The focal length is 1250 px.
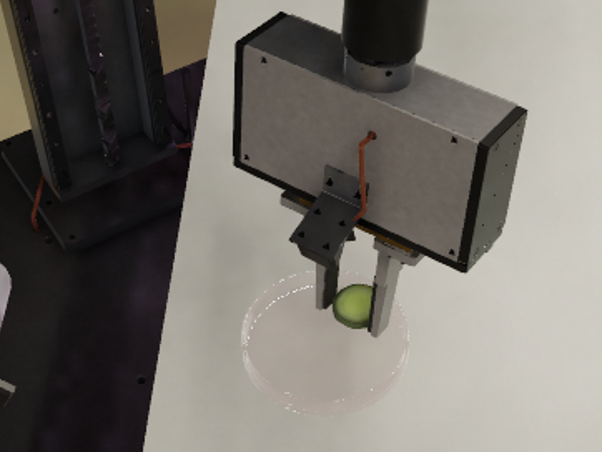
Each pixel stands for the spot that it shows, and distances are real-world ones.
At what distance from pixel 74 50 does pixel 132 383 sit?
338 mm

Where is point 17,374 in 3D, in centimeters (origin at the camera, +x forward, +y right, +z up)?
(123.0, -27.8, -14.6)

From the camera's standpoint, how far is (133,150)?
1.362 m

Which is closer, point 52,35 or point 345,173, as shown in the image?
point 345,173

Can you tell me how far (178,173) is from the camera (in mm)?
1393

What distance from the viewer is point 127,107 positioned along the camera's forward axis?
1347 mm

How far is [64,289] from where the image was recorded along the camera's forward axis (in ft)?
4.271

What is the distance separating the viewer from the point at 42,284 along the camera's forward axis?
1.307m

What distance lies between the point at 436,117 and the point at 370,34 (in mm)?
53

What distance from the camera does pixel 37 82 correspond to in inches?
47.70

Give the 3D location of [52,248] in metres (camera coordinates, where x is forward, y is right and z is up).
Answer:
(1.341, -0.267, -0.024)

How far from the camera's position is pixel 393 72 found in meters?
0.626

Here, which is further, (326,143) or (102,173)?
(102,173)

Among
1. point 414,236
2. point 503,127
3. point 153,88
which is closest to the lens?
point 503,127

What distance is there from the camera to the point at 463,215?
24.92 inches

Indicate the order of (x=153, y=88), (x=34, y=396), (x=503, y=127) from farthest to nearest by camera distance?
(x=153, y=88) → (x=34, y=396) → (x=503, y=127)

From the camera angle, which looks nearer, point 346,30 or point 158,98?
point 346,30

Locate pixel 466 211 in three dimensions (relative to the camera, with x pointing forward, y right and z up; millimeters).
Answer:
(630, 84, 7)

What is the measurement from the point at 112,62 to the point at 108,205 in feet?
0.532

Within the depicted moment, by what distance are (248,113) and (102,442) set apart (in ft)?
1.898

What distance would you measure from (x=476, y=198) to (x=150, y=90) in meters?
0.739

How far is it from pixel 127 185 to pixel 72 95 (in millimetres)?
133

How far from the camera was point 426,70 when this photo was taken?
652mm
